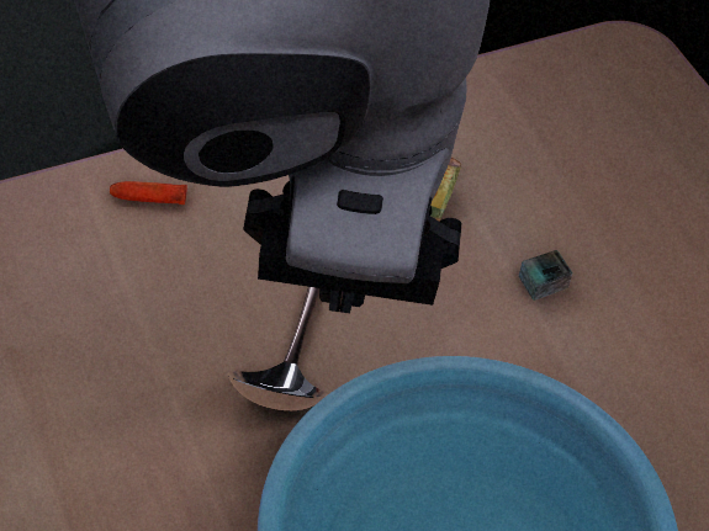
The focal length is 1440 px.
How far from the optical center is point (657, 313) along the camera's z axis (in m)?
1.112

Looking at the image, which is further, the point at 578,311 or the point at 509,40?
the point at 509,40

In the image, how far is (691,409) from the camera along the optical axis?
1.058 m

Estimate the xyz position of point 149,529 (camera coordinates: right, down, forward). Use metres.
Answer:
(-0.138, 0.178, 0.969)

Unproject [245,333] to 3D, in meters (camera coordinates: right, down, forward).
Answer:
(-0.081, 0.051, 1.076)

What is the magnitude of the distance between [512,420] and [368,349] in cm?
14.7

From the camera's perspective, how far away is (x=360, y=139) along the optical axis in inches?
26.62

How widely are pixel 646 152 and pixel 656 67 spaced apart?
0.354 ft

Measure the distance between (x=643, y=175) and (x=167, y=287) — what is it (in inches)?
16.09

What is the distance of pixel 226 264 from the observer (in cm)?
111.6

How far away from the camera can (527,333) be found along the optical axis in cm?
109.2

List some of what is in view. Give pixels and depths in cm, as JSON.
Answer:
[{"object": "metal ladle", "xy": [282, 389], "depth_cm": 104.0}, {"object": "small dark green block", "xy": [549, 279], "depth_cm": 110.1}]

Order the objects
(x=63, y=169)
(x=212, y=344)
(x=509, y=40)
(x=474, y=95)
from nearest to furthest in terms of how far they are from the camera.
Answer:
1. (x=212, y=344)
2. (x=63, y=169)
3. (x=474, y=95)
4. (x=509, y=40)

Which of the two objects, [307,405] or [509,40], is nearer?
[307,405]

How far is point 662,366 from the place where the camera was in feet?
3.545

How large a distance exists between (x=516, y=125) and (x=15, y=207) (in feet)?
1.391

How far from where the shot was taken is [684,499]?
101.0 centimetres

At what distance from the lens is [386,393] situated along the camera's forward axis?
95.3cm
